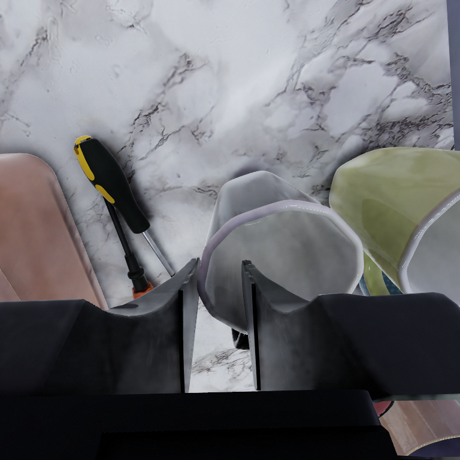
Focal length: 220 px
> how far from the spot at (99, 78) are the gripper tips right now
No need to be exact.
6 in
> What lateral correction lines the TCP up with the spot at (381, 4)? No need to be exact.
4 in right
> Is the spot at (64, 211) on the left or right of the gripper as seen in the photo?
left
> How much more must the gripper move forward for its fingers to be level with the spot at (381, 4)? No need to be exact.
5 in
